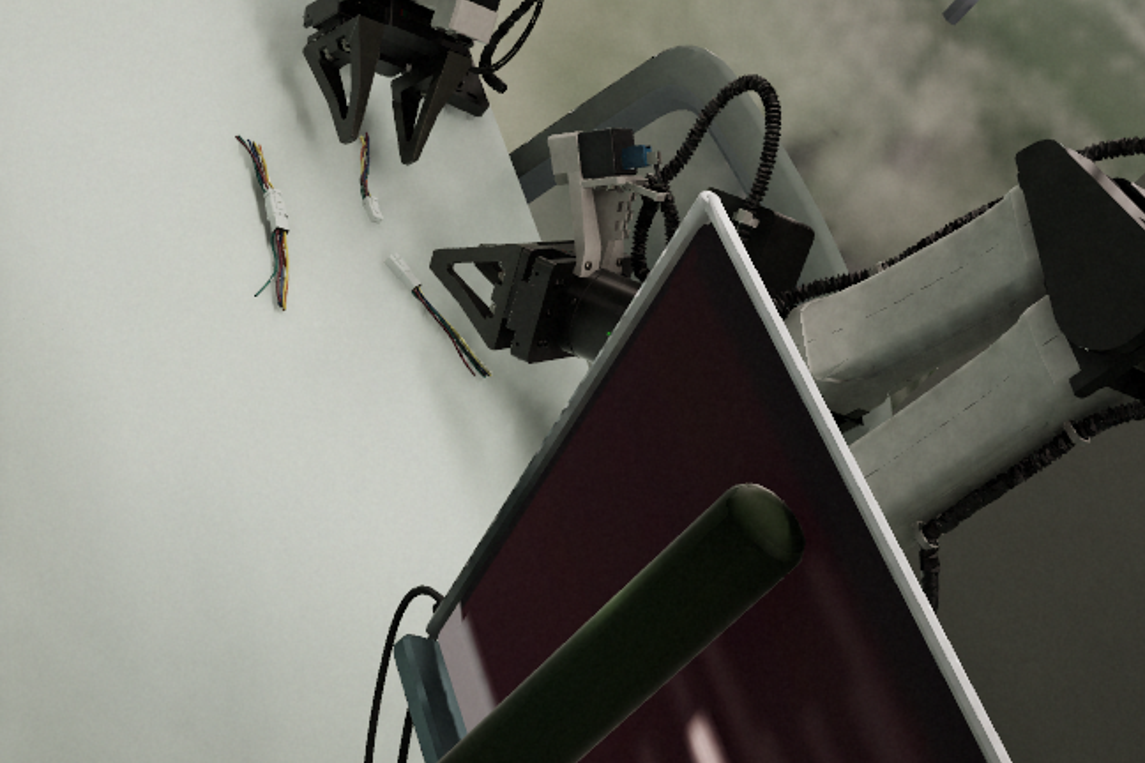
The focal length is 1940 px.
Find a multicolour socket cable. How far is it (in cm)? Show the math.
Pixel: (400, 265)
Edge pixels: (389, 256), (485, 377)
Size in the image = sqrt((485 - 389)**2 + (377 - 256)**2) = 154 px
Real size ~ 10.1 cm
Depth = focal length * real size / size in the image = 1940 * 10.1 / 154 = 127.2 cm
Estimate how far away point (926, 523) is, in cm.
101.4
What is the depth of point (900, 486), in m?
1.001
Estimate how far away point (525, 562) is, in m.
0.705
